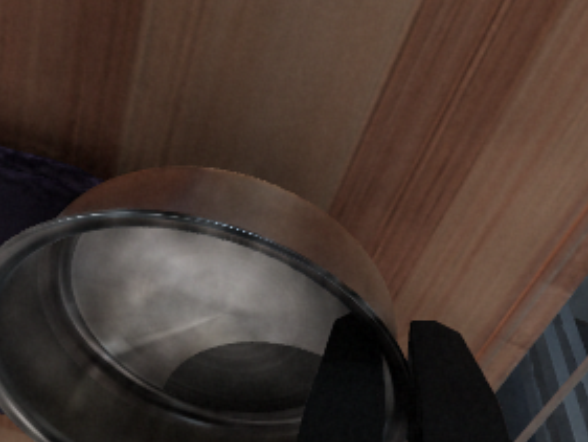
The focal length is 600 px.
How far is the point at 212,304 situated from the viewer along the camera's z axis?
156 millimetres

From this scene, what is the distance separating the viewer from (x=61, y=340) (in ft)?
0.54

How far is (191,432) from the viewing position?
0.578ft

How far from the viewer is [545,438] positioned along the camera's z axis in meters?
0.39

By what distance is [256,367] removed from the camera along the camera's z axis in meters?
0.17

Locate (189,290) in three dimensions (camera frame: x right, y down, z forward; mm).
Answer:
(-25, 19, 154)

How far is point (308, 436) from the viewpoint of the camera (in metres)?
0.10

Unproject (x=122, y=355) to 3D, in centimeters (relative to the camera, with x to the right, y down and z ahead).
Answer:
(-4.7, 3.9, 17.2)

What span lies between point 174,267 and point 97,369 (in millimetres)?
45

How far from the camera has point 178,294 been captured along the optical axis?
156 millimetres

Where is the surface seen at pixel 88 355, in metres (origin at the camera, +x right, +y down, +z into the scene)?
(-0.055, 0.038, 0.170)

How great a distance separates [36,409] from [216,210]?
0.08m

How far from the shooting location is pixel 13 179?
6.80 inches

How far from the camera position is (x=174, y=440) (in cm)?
17.3
